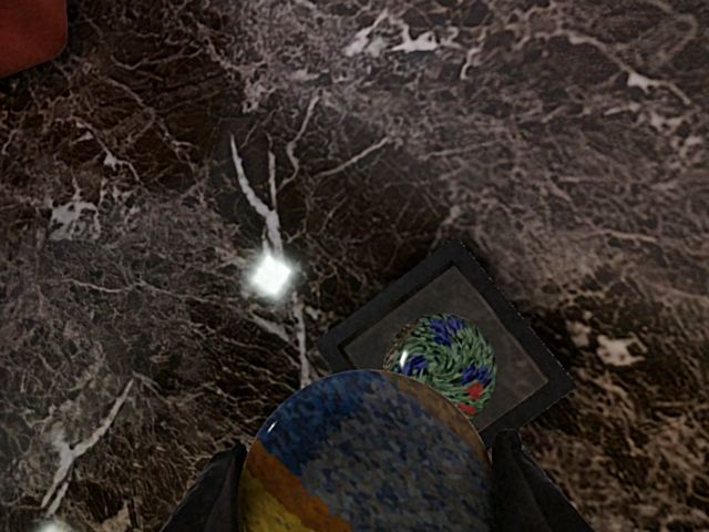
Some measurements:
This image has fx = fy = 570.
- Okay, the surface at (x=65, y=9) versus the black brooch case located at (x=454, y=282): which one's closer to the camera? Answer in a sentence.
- The black brooch case located at (x=454, y=282) is closest.
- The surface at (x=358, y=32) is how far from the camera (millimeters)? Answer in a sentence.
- The surface at (x=358, y=32) sits about 272 mm away.
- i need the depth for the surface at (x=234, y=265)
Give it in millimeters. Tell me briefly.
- Depth: 262 mm.
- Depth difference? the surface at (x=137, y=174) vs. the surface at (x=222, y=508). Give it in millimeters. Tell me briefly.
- by 202 mm
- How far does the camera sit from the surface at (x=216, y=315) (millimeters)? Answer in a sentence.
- It's 259 mm away.
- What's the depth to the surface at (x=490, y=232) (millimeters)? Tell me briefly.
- Somewhere near 235 mm.
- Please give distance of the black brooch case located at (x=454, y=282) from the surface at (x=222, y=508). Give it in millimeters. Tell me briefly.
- ~153 mm
